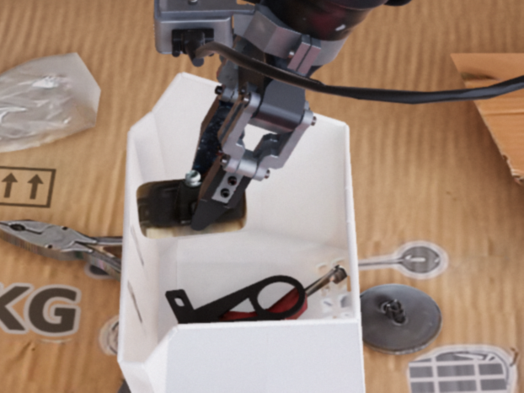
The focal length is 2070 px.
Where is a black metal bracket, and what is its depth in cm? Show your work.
Position in the image: (226, 303)
Edge pixels: (173, 312), (305, 293)
Span in the image = sqrt((305 - 173)**2 + (312 - 293)**2) = 133 px
Actual span ~ 8.3 cm
Distance = focal length * actual span / span in the image = 2070 * 8.3 / 133 = 129.2 cm
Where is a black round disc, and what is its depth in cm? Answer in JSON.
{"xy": [413, 324], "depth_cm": 132.2}
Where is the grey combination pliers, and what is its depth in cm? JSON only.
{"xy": [24, 237], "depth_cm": 138.5}
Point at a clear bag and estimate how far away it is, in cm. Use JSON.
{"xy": [57, 84], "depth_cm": 150.3}
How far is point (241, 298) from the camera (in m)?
1.296
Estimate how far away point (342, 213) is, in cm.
131.4
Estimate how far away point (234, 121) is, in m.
1.119
